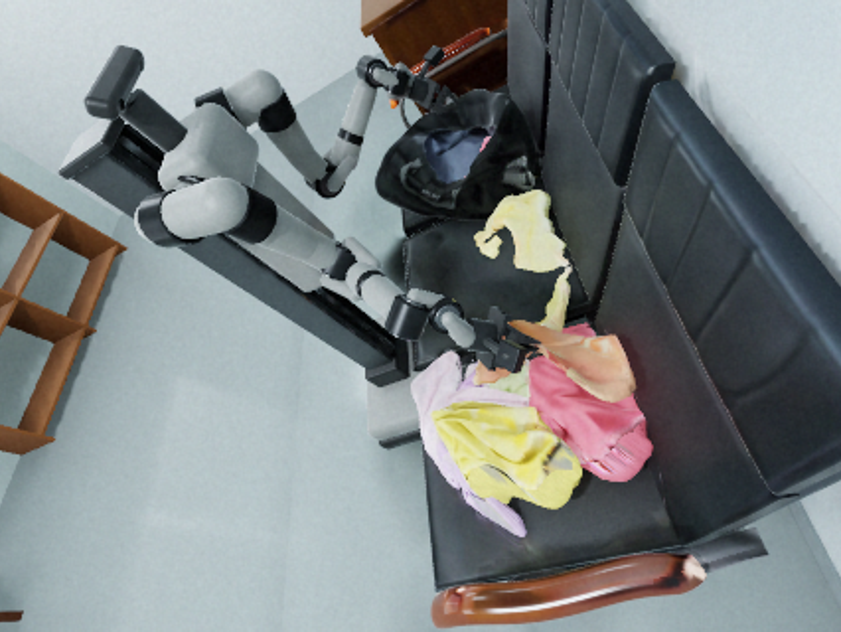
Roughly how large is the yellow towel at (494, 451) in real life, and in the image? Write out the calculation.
Actual size ≈ 26.6 cm
Edges: (446, 446), (580, 462)
Size in pixels = sqrt((580 - 446)^2 + (462 - 446)^2) = 135 px
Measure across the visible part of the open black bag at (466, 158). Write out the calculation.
Actual size ≈ 48.2 cm
Edges: (397, 205), (526, 118)
Size in pixels = sqrt((526 - 397)^2 + (205 - 118)^2) = 156 px
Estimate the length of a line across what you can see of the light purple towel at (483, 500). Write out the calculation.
Actual size ≈ 16.6 cm
Edges: (458, 481), (525, 533)
Size in pixels = sqrt((525 - 458)^2 + (533 - 481)^2) = 85 px
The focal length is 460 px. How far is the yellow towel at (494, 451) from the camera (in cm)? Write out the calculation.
Distance = focal length * actual size / size in pixels = 460 * 26.6 / 135 = 90.6 cm
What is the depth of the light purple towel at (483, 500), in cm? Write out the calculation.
Distance = focal length * actual size / size in pixels = 460 * 16.6 / 85 = 89.8 cm
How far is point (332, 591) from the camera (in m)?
1.530
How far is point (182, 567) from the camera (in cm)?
188.0
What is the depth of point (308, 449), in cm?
186.6
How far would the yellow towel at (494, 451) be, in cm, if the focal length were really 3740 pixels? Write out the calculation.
Distance = focal length * actual size / size in pixels = 3740 * 26.6 / 135 = 736.9 cm
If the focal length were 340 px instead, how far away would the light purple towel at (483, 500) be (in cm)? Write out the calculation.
Distance = focal length * actual size / size in pixels = 340 * 16.6 / 85 = 66.4 cm
